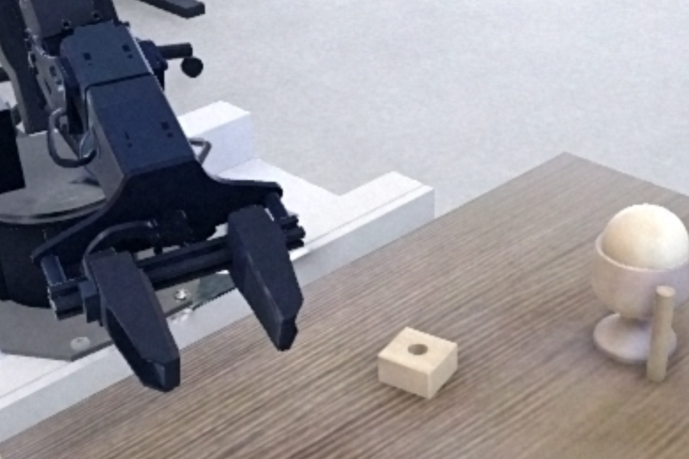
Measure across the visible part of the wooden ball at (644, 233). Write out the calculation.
Real size ~ 3.2 cm
Endpoints: (644, 204), (644, 267)
Size in pixels = 267 - 204 = 63 px
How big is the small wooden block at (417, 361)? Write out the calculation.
Real size ~ 3.6 cm
Endpoints: (383, 349), (451, 374)
Size in pixels = sqrt((451 - 383)**2 + (374 - 349)**2) = 72 px
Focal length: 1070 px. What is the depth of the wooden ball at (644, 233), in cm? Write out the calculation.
Depth = focal length * real size / size in pixels = 1070 * 3.2 / 63 = 54.3 cm
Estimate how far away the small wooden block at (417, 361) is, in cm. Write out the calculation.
Depth = focal length * real size / size in pixels = 1070 * 3.6 / 72 = 53.5 cm
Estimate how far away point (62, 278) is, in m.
0.395
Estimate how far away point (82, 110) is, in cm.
42.9
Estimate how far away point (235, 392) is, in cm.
53.9
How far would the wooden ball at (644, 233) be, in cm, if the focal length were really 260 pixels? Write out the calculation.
Depth = focal length * real size / size in pixels = 260 * 3.2 / 63 = 13.2 cm
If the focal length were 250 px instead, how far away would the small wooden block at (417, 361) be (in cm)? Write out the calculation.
Depth = focal length * real size / size in pixels = 250 * 3.6 / 72 = 12.5 cm
